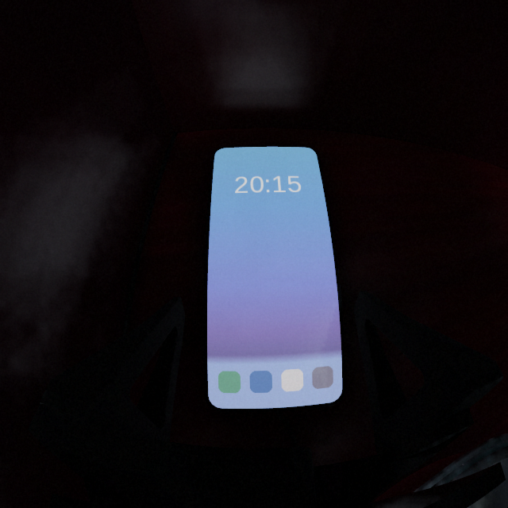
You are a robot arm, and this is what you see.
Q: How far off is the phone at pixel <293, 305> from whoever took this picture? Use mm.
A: 128
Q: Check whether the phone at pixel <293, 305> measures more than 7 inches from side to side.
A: No.
